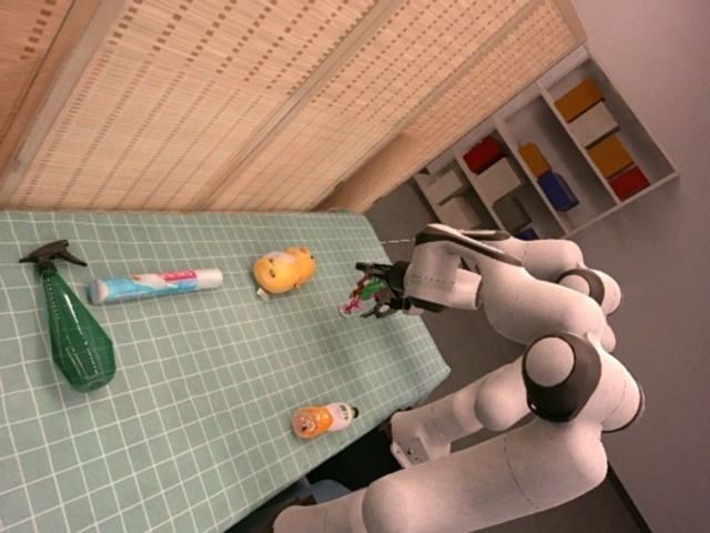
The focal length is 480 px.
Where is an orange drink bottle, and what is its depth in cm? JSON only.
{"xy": [337, 412], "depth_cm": 117.3}
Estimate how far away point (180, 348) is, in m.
1.025
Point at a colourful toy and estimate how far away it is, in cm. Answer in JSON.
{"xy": [343, 310], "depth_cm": 126.7}
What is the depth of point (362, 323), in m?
1.548
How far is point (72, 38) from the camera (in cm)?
68.3
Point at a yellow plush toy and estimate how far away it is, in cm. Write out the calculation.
Position in the image: (275, 273)
Opposite edges: (278, 251), (290, 288)
Span in pixels = √((290 - 278)² + (288 - 251)²) = 39 px
Real span ≈ 10.7 cm
Depth = focal length × real span / span in pixels = 480 × 10.7 / 39 = 131.7 cm
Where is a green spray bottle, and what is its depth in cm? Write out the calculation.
Position in the image: (72, 332)
Opposite edges: (72, 291), (88, 392)
Span in pixels = √((88 - 72)² + (392 - 291)²) = 102 px
Real span ≈ 18.6 cm
Depth = focal length × real span / span in pixels = 480 × 18.6 / 102 = 87.5 cm
